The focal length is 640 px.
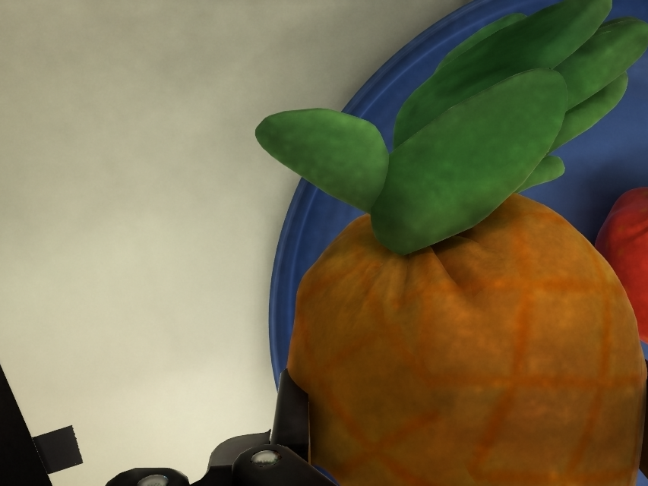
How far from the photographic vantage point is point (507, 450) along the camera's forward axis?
0.118 metres

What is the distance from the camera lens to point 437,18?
242 millimetres

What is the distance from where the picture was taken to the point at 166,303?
266mm

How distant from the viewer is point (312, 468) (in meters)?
0.108

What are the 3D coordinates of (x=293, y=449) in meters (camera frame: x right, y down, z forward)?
(-0.006, 0.039, 0.120)

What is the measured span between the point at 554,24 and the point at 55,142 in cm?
19.5

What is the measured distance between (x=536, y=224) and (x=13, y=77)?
0.669 ft

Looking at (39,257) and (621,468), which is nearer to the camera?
(621,468)

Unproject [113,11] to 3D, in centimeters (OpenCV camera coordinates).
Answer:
(-7.7, -8.5, 24.0)

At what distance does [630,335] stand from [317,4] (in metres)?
0.167

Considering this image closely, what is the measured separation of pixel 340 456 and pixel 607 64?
0.098 metres

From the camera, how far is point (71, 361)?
0.271m

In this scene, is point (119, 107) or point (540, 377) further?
point (119, 107)

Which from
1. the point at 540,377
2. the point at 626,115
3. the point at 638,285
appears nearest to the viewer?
the point at 540,377

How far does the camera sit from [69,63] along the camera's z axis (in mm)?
244

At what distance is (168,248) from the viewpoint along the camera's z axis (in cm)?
26.1

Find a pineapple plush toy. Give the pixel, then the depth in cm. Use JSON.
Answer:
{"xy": [471, 279], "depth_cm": 12.5}

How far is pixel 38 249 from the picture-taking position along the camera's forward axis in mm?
260
